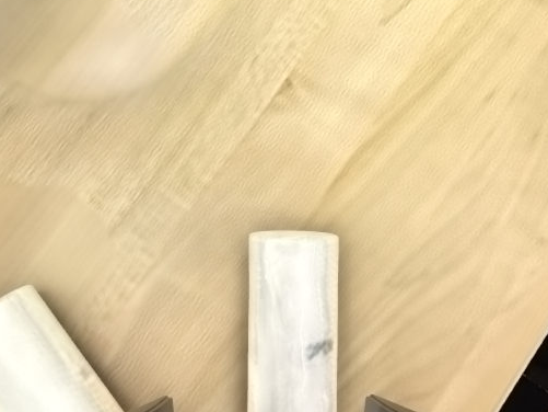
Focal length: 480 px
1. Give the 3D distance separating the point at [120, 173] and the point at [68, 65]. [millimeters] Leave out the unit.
53
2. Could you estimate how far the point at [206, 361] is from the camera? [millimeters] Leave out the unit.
208
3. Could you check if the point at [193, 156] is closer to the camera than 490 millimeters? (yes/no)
Yes.
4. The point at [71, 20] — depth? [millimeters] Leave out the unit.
205
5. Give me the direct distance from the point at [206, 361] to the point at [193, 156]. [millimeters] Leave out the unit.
84
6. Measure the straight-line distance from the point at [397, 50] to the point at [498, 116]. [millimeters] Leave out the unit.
52
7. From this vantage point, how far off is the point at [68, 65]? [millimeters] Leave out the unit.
205
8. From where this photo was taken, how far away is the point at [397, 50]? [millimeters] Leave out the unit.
205
